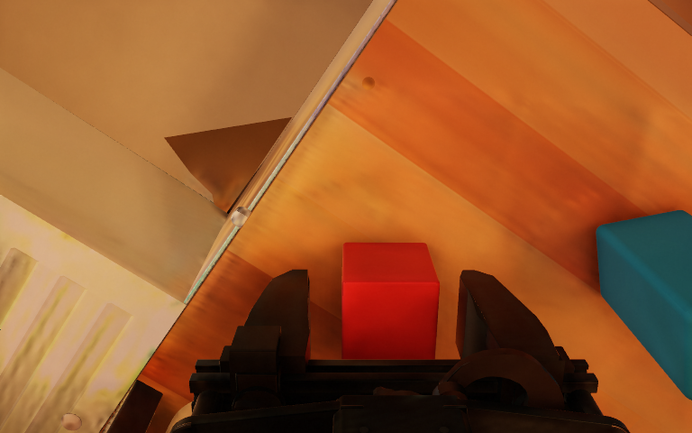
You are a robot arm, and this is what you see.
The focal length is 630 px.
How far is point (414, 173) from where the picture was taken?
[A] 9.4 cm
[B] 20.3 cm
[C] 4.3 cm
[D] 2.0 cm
B
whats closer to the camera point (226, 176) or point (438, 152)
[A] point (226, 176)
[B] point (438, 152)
B
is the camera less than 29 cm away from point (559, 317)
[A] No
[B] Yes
B
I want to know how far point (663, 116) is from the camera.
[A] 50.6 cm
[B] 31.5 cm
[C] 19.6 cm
C
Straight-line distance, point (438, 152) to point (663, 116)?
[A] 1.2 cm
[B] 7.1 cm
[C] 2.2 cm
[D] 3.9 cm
B
